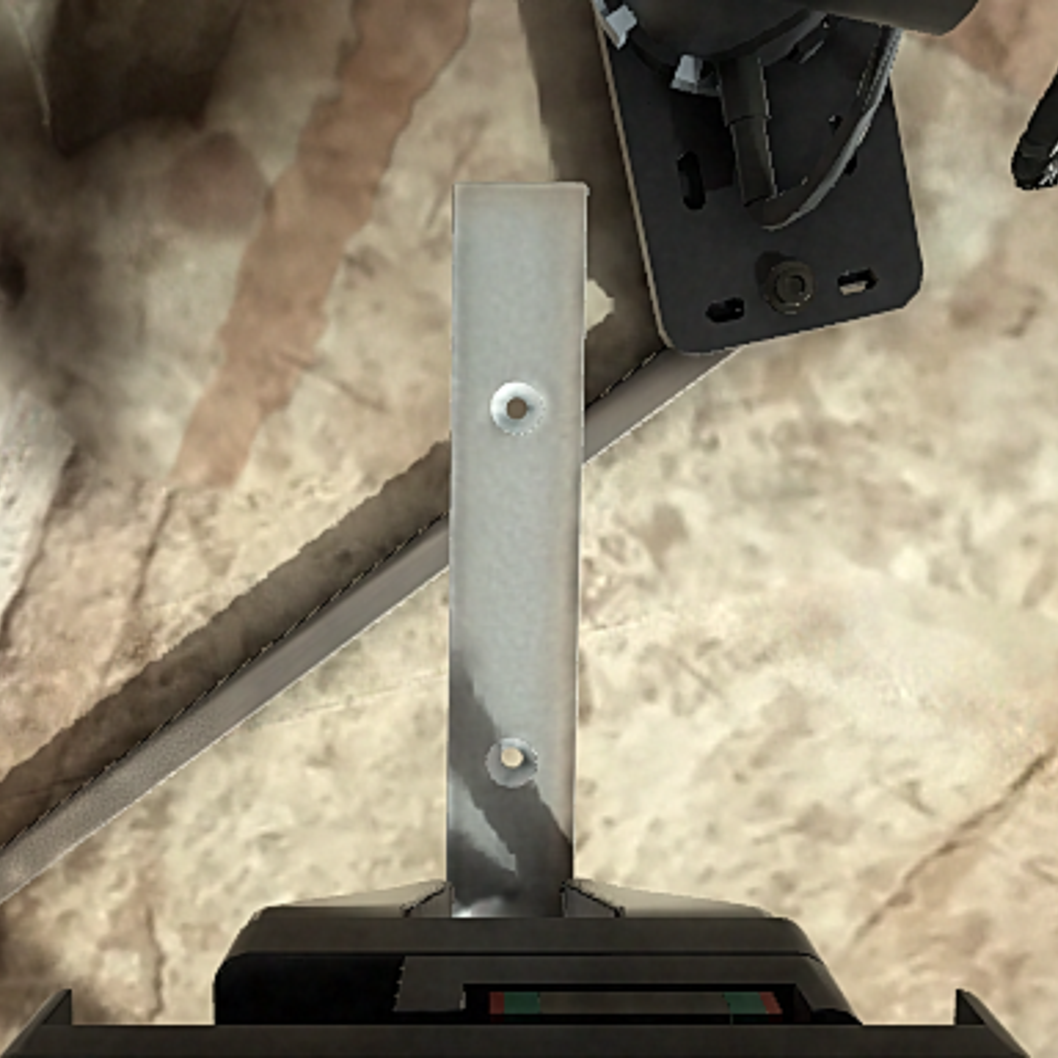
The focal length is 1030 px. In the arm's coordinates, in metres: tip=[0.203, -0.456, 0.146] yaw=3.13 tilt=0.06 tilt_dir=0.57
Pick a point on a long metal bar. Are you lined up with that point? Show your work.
Long metal bar: at (9, 874)
Where the gripper would land: (525, 727)
Offset right in the image: about -0.156 m
Offset up in the image: about -0.045 m
Image right, in the arm's axes = (cos(yaw), sin(yaw)) = (cos(3.13), sin(3.13)) = (-1.000, 0.012)
Image up, in the arm's axes = (-sin(yaw), cos(yaw)) = (-0.012, -1.000)
Move = offset right * image right + offset up * image up = -0.156 * (-1.000, 0.012) + (-0.045) * (-0.012, -1.000) = (0.157, 0.043) m
Target = tip + move = (0.203, -0.456) + (0.157, 0.043) = (0.360, -0.413) m
Distance to move = sqrt(0.157^2 + 0.043^2) = 0.163 m
Lined up (within 0.02 m)? 0.163 >= 0.02, so no
